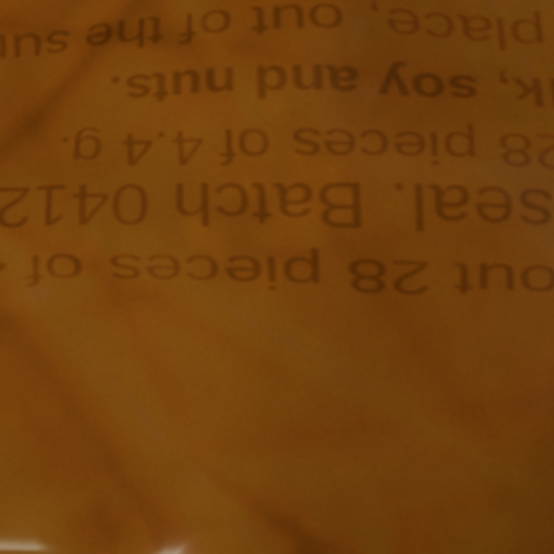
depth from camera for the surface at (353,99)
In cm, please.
I'd say 7.8 cm.
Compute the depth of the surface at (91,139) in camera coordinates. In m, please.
It's about 0.083 m away.
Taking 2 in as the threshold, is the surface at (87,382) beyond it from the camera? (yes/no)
yes
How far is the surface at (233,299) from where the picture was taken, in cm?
It's about 7.9 cm away.
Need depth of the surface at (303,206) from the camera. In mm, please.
It's about 78 mm away.
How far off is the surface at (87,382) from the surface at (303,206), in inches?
Around 0.8 in.
